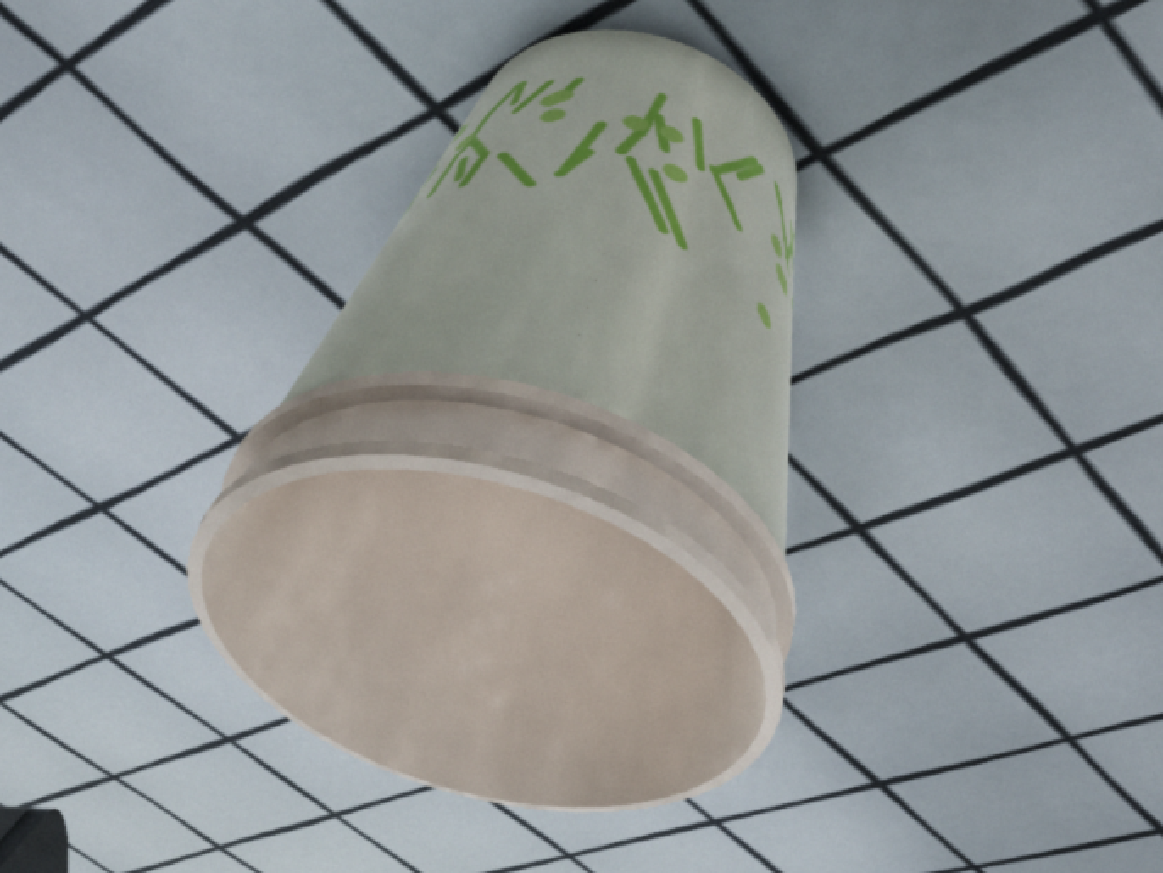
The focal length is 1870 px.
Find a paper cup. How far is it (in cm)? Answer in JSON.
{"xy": [500, 361], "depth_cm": 21.2}
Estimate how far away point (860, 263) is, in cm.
29.3
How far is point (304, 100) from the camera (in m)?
0.290
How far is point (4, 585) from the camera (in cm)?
41.7
